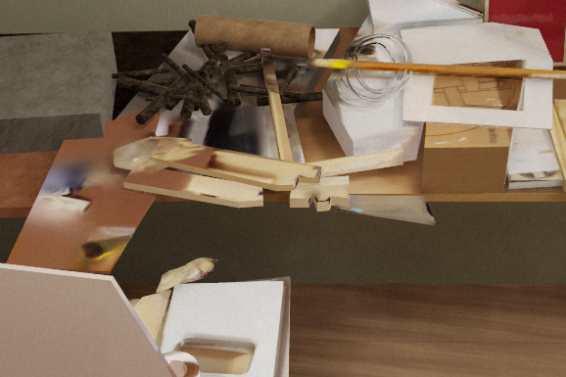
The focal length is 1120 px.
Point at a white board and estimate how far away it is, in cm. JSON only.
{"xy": [211, 307], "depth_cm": 186.1}
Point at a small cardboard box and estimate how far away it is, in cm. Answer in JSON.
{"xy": [455, 159], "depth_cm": 191.0}
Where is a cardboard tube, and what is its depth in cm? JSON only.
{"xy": [259, 31], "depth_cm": 223.9}
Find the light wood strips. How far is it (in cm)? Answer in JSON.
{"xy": [563, 146], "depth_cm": 199.8}
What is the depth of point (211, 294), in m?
1.887
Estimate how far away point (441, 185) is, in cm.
195.0
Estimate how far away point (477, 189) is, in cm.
194.9
